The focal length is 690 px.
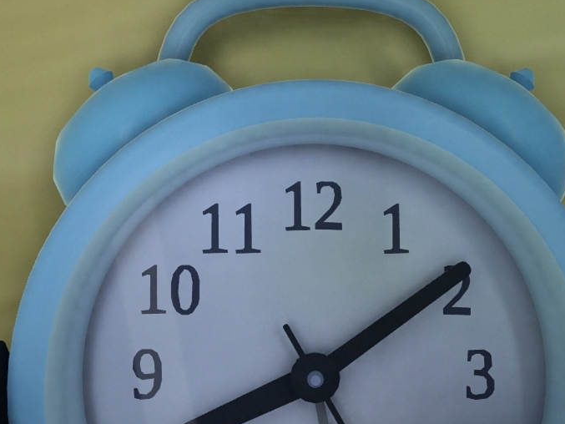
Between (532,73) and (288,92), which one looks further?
(532,73)

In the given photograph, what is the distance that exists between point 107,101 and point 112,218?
0.063 ft

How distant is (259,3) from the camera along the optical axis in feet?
0.396

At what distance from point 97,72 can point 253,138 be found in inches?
1.41

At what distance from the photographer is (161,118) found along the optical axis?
0.335 feet

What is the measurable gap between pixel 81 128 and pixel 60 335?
0.030 meters

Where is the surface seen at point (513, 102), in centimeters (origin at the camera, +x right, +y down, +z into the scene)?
(3.4, -1.6, 10.2)

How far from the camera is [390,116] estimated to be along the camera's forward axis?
3.77 inches

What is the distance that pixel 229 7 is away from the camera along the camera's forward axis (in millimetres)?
120

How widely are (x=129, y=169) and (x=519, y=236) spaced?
0.181 ft

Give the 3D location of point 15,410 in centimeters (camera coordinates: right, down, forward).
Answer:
(-3.6, 2.7, 9.4)

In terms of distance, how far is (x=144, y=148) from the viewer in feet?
0.314

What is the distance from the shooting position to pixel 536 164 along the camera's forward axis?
0.102 meters

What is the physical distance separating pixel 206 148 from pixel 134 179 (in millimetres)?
11

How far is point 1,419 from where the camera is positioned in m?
0.099

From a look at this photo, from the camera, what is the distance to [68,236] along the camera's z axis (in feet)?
0.312

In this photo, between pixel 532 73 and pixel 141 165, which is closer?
pixel 141 165

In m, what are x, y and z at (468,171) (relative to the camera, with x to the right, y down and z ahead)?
(0.026, -0.006, 0.096)

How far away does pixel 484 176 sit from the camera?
95 mm
